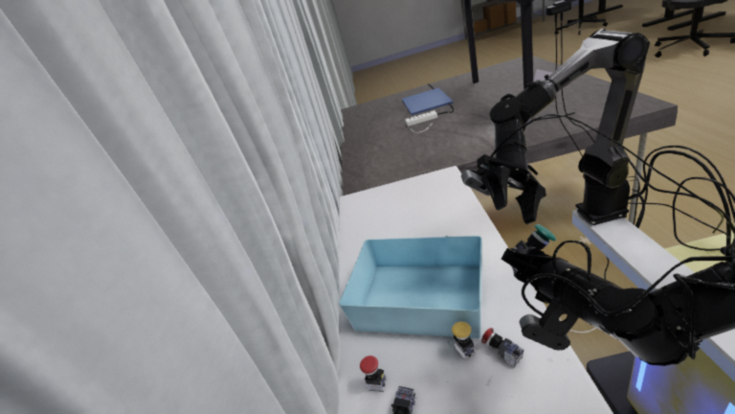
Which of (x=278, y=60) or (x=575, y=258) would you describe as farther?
(x=575, y=258)

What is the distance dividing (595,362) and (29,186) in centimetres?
159.5

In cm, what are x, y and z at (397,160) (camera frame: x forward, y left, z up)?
(162.7, -13.4, 20.6)

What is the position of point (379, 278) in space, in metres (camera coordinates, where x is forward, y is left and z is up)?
(1.015, -0.033, -0.198)

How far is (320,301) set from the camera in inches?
26.29

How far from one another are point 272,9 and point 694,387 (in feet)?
4.696

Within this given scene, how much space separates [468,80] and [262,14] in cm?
174.2

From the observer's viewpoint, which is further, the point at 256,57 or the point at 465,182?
the point at 465,182

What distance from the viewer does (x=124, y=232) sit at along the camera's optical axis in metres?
0.218

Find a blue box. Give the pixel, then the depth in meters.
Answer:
(414, 285), 0.959 meters

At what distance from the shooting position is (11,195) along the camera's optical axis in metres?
0.166

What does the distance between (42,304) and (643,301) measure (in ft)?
1.597

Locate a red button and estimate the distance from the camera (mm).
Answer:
(505,352), 710 mm

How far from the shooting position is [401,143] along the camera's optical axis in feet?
5.810

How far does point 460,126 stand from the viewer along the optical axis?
5.754ft

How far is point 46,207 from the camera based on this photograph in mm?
180

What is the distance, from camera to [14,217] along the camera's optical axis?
16.6cm

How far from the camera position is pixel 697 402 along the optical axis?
84.2 cm

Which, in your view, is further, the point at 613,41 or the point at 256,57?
the point at 613,41
